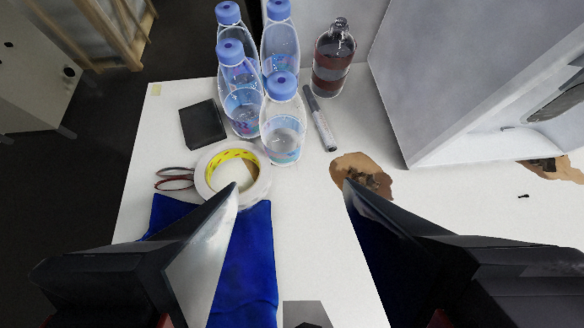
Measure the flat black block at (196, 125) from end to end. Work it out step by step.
True span ~ 6.7 cm
Endpoints: (183, 130), (221, 118)
Apparent span = sqrt((221 - 183)**2 + (130 - 118)**2) = 40 px
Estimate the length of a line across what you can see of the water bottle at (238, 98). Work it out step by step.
True span ~ 6.1 cm
Endpoints: (221, 102), (264, 94)
Apparent span = sqrt((264 - 221)**2 + (102 - 94)**2) = 44 px
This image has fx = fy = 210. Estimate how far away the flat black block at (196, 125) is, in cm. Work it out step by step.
Depth = focal length * true span / apparent span = 210 * 6.7 / 40 = 35.2 cm
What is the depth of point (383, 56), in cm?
35.5
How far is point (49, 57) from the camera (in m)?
1.156
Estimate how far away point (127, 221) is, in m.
0.320
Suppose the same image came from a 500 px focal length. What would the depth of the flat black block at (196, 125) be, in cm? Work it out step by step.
Depth = focal length * true span / apparent span = 500 * 6.7 / 40 = 83.8 cm
